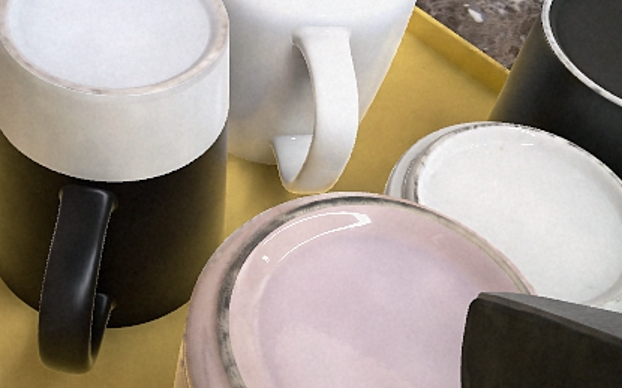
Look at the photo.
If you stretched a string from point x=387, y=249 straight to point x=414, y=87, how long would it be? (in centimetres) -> Somewhere around 22.0 cm.
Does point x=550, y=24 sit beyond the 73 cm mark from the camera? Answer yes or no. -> no
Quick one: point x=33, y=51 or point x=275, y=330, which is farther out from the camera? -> Point x=33, y=51 is more distant.
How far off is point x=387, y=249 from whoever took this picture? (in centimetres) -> The depth is 21.4 cm.
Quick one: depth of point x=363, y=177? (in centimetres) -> Roughly 38.1 cm from the viewpoint.
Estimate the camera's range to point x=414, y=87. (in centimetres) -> Around 42.3 cm.
